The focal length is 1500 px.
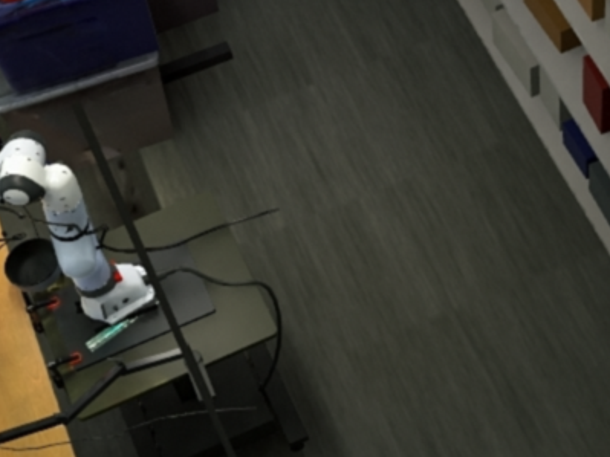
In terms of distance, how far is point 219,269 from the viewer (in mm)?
4632

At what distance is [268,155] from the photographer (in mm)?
5840

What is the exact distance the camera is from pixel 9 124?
220.81 inches

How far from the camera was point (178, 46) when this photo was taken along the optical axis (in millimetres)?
6238

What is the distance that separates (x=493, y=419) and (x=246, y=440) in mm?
835

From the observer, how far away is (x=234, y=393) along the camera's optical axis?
16.558ft

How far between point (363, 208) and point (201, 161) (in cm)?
69.7

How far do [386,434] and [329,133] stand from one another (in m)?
1.34

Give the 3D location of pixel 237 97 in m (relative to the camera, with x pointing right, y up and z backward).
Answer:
(-0.269, 0.526, -6.033)

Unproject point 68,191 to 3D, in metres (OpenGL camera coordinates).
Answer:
(-0.637, 0.098, -4.063)

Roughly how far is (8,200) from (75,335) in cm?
69.9

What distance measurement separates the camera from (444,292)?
5359 millimetres

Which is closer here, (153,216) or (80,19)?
(153,216)

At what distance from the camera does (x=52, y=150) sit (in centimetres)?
580.5

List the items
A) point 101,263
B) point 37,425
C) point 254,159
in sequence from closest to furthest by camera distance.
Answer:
point 37,425, point 101,263, point 254,159

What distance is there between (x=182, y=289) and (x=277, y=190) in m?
1.22

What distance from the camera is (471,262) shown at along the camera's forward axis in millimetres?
5415

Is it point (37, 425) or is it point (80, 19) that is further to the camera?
point (80, 19)

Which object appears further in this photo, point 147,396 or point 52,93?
point 52,93

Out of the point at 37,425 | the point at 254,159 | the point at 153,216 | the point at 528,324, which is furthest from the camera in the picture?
the point at 254,159

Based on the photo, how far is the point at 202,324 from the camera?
452.6 centimetres

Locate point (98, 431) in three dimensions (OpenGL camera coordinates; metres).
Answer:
(-0.722, -0.712, -5.254)

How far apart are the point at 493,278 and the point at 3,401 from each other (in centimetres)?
182.4
